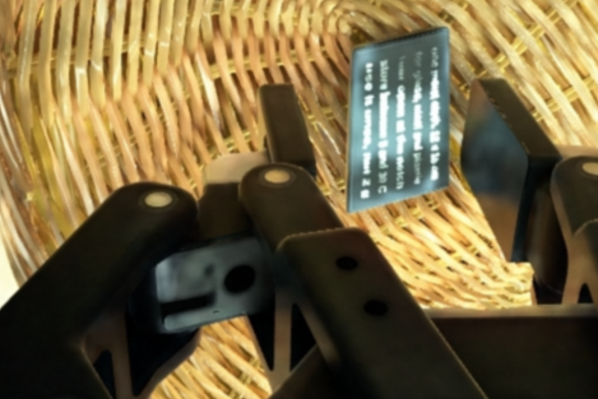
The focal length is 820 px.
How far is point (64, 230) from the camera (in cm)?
16.3
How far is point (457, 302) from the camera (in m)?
0.217
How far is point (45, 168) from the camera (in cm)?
15.7
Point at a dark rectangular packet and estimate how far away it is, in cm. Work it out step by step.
Location: (416, 107)
Edge pixels: (347, 119), (450, 119)
Apparent span = 450 - 347 = 103 px
Actual span: about 2.2 cm
Distance from the camera = focal length * actual span / apparent span = 820 * 2.2 / 103 = 17.5 cm
